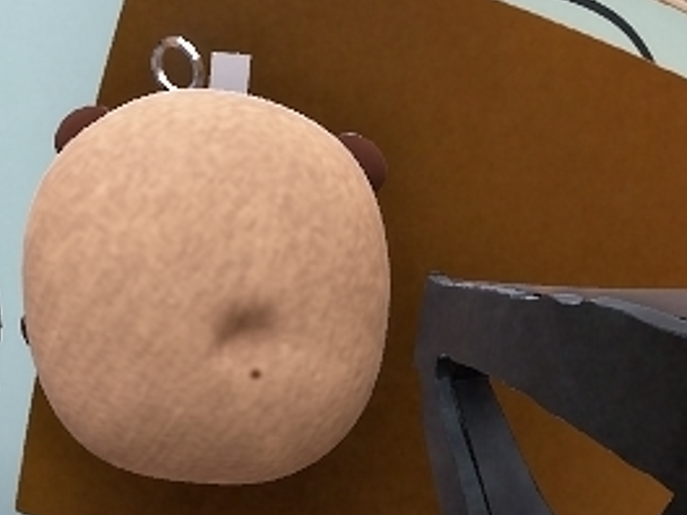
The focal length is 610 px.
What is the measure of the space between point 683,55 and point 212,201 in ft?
0.610

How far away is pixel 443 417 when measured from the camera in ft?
0.260

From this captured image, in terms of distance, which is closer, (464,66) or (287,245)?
(287,245)

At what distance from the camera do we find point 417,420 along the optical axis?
11.6 cm

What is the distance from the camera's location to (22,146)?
15.6 centimetres

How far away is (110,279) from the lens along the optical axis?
6.6cm

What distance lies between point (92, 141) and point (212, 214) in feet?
0.058

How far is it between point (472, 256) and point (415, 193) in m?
0.016

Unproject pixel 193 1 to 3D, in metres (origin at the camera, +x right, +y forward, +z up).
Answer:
(-0.024, 0.090, 0.042)

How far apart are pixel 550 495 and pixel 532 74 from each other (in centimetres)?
9.1

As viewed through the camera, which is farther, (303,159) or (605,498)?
(605,498)

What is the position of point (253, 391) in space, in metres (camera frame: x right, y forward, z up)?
(-0.011, 0.073, -0.017)

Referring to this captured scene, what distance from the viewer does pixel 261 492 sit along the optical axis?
0.380 feet

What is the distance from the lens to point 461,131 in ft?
0.337

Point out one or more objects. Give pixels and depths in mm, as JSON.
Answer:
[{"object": "brown plush toy", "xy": [183, 310], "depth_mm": 67}]

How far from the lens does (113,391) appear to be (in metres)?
0.071

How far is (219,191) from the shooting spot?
66 mm
